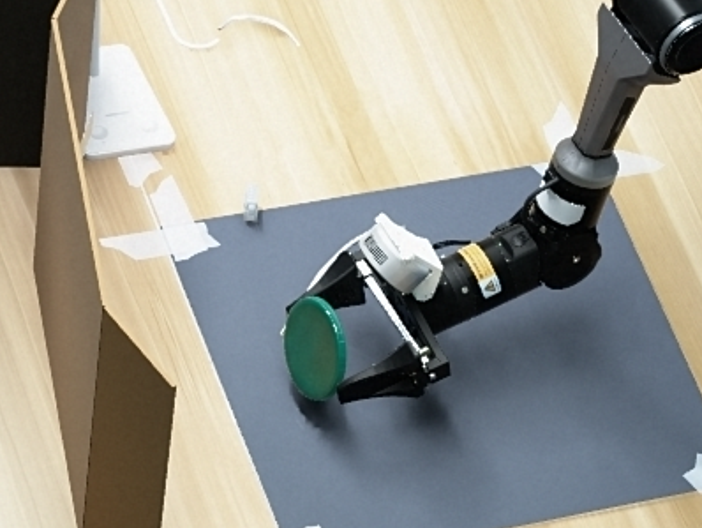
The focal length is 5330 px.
| the green round disc @ x=314, y=324 depth estimate | 14.7 ft. |
| distance camera to point x=632, y=218 | 15.5 ft. |
| depth to point x=59, y=472 | 14.6 ft. |
| point x=491, y=136 distance from the green round disc @ x=314, y=324 | 1.2 ft. |
| camera-to-point x=470, y=182 distance | 15.5 ft. |
